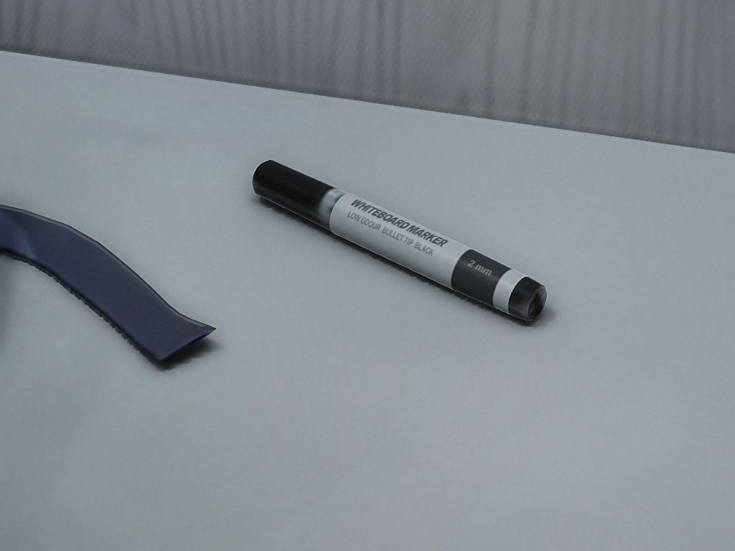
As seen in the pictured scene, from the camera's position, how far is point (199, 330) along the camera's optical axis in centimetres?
78.7

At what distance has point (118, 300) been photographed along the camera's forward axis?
810mm

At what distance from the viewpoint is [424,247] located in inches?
32.67

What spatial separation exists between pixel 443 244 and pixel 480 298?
2.8 cm

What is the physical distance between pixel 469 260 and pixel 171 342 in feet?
0.415

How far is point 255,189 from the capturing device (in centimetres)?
87.6

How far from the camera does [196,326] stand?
31.12 inches

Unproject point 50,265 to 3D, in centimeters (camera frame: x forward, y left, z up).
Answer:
(83.0, 12.9, 0.4)

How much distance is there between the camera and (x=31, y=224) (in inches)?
33.63

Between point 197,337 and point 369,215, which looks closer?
point 197,337

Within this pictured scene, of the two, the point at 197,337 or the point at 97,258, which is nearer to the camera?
the point at 197,337

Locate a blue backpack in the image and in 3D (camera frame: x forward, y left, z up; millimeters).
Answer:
(136, 307), at (805, 91, -13)

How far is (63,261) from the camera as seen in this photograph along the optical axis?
832 millimetres

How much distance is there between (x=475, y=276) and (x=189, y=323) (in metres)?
0.117

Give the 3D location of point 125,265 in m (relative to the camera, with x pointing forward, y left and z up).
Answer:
(0.831, 0.098, 0.004)

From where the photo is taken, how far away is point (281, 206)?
0.873 metres

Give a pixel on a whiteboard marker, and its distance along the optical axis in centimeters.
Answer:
(369, 221), 84.4 centimeters

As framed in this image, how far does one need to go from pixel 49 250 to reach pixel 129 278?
0.040 m

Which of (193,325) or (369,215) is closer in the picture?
(193,325)
